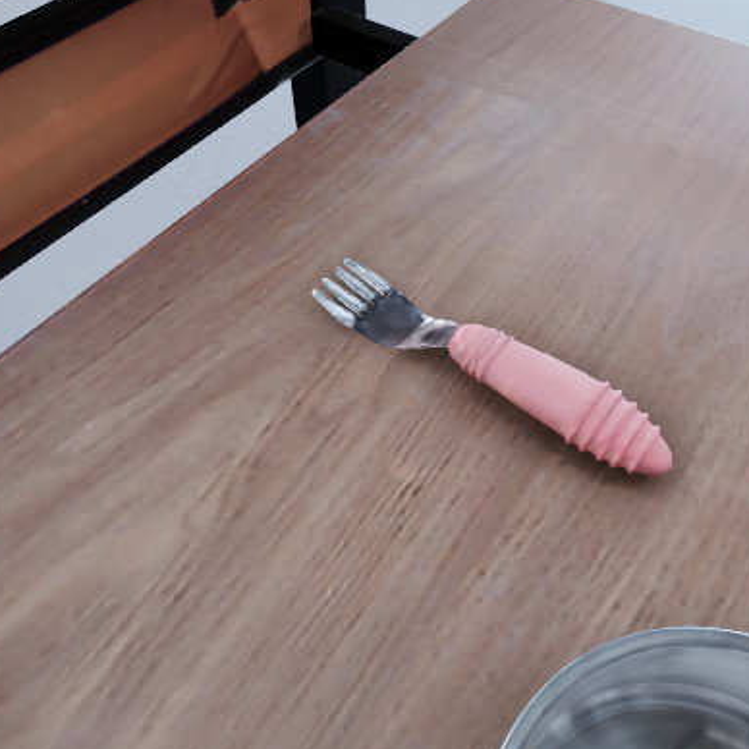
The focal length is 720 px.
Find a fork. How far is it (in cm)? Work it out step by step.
Location: (475, 352)
Edges: (355, 290), (671, 457)
Size in pixels = sqrt((671 - 355)^2 + (457 - 290)^2) = 357 px
True size: about 12.2 cm
Depth = focal length * true size / size in pixels = 720 * 12.2 / 357 = 24.6 cm
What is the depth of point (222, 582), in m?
0.206
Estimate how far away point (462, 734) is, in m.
0.180
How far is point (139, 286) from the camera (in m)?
0.278
